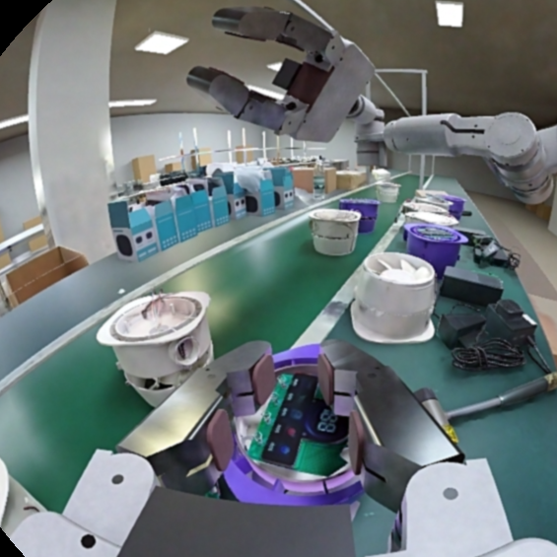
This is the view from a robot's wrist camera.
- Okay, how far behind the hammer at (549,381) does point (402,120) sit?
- 17.8 centimetres
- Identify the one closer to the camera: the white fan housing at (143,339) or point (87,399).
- the white fan housing at (143,339)
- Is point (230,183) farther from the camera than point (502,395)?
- yes
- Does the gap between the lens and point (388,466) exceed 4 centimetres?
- yes
